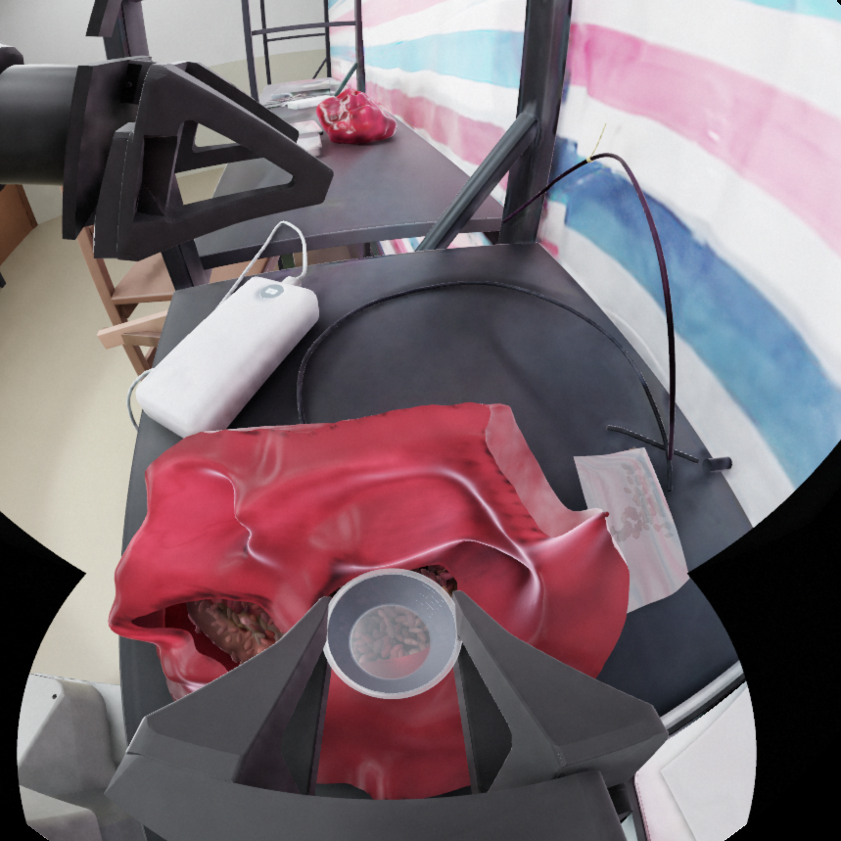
measured fingertip distance to the white power bank seen at (x=196, y=375): 19.1 cm
the thin black cord seen at (x=456, y=284) z-depth: 35.1 cm
left-right and up-down from the gripper's centerline to the thin black cord seen at (x=456, y=284): right 6.1 cm and up 10.6 cm
